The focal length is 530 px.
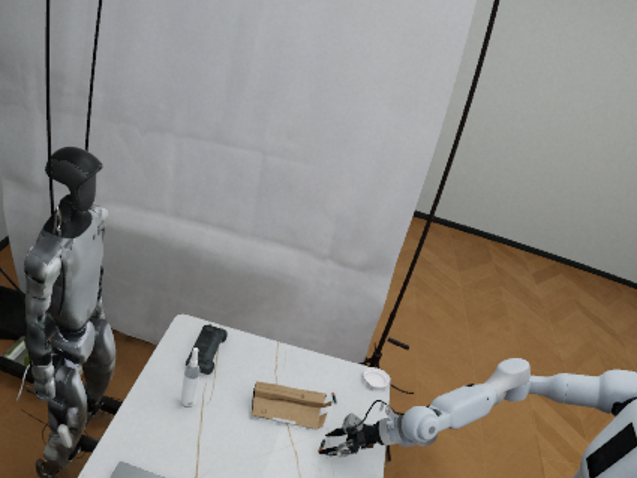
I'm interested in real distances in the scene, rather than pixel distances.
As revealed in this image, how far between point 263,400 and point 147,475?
1.387 feet

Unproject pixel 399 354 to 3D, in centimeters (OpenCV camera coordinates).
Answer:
(49.9, 68.5, 313.4)

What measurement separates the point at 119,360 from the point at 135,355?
0.094 metres

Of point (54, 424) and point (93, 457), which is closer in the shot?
point (93, 457)

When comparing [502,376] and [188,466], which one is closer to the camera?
[188,466]

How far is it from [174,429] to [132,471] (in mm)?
198

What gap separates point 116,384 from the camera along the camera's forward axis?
236.4 centimetres

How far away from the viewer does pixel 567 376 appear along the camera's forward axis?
138.9 cm

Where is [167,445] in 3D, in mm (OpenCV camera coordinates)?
(-395, 560, 1312)

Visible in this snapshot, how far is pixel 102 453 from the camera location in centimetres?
122.5

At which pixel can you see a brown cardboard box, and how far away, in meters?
[267, 399], 1.514 meters

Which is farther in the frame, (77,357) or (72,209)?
(77,357)

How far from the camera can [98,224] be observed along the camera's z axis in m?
1.273

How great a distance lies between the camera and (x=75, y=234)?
3.829ft

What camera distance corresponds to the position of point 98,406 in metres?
1.722

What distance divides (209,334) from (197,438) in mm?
409

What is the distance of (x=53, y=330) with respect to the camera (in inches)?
46.79

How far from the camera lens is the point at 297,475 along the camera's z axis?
4.410 feet
